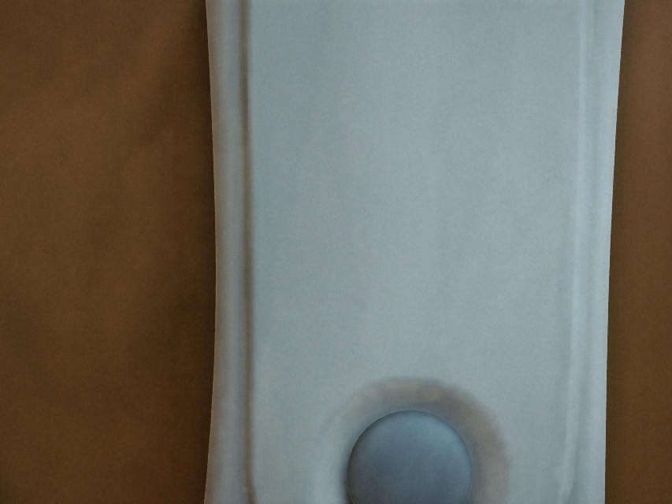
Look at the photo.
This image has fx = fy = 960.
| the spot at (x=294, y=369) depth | 10.5cm |
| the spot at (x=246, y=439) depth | 10.8cm |
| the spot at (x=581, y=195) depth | 10.4cm |
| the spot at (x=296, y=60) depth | 10.2cm |
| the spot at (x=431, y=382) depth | 10.4cm |
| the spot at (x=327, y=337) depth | 10.4cm |
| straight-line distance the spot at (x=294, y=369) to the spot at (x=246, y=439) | 1.0cm |
